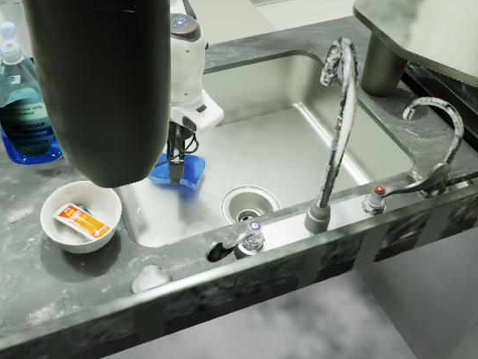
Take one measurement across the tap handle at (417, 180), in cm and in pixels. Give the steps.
Physical span ≈ 12.2 cm
Edges: (370, 197), (450, 169)
Span in the image = √((450 − 370)² + (197 − 169)²) = 85 px
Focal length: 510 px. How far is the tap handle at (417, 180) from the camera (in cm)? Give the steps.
Distance from the camera = focal length × physical span ÷ span in the image = 510 × 12.2 ÷ 85 = 73.2 cm
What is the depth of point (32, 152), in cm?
86.9
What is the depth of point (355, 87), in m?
0.609
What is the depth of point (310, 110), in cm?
120.4
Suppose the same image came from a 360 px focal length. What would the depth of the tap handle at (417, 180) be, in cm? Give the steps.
Distance from the camera = focal length × physical span ÷ span in the image = 360 × 12.2 ÷ 85 = 51.7 cm
